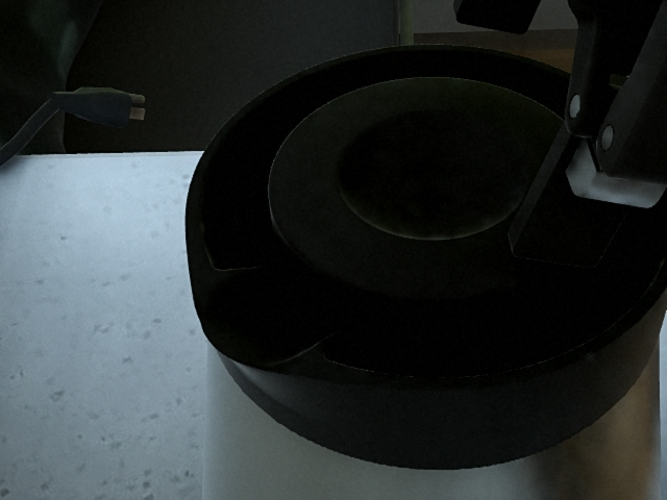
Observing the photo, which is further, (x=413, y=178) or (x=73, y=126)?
(x=73, y=126)

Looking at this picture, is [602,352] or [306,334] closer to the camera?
[602,352]

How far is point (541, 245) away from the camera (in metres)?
0.300

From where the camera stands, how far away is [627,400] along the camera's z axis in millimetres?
351

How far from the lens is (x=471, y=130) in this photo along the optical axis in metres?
0.362

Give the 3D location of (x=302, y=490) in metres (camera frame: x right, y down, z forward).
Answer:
(-0.008, 0.065, 0.355)

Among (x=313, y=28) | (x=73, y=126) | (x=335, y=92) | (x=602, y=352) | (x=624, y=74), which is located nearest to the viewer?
(x=624, y=74)

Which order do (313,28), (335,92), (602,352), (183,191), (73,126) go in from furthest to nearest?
(313,28)
(73,126)
(183,191)
(335,92)
(602,352)

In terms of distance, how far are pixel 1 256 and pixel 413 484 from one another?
12.23 inches

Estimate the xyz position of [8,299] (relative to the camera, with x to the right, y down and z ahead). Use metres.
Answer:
(-0.141, 0.022, 0.573)

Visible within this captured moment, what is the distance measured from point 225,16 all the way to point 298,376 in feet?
3.613

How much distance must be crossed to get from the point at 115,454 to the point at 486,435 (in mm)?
230

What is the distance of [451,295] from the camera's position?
31.9 cm

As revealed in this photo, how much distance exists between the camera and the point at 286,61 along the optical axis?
131.5 cm

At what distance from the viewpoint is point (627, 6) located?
26.6cm

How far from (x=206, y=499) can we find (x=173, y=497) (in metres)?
0.078

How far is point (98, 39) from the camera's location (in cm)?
135.5

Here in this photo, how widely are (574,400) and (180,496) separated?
217 millimetres

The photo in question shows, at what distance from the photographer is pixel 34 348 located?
552mm

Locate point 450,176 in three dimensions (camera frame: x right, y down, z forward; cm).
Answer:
(3.2, -2.0, 35.8)

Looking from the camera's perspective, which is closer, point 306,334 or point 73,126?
point 306,334

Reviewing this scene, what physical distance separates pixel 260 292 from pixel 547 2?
1761 millimetres

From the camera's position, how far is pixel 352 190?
0.349m
